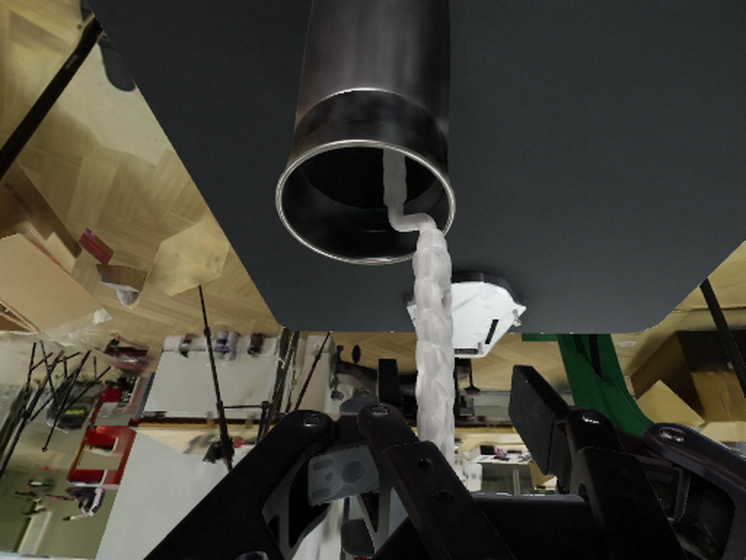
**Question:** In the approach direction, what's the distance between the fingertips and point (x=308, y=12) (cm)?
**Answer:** 22.9 cm

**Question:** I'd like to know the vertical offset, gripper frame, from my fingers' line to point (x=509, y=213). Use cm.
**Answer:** up: 4.1 cm

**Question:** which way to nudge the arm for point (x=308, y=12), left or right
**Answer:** left

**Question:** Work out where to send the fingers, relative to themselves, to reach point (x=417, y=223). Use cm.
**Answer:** left: 0.8 cm, up: 5.7 cm and forward: 5.5 cm

